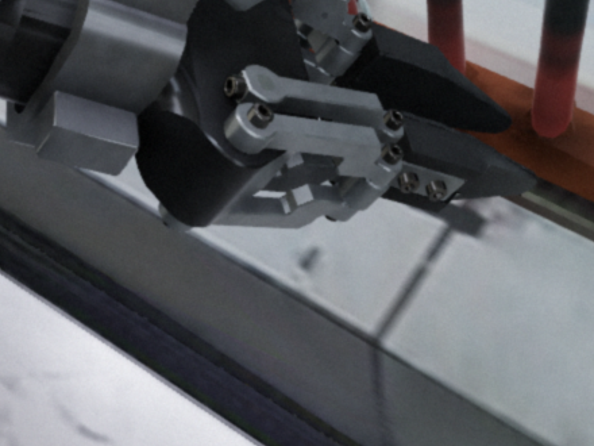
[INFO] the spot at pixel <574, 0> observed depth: 33.5 centimetres
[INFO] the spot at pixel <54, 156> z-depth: 20.2 centimetres
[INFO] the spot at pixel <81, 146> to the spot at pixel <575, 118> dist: 26.6 centimetres
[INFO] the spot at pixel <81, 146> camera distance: 20.1 centimetres
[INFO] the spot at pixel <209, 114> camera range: 20.7 centimetres
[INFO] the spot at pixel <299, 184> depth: 25.3 centimetres
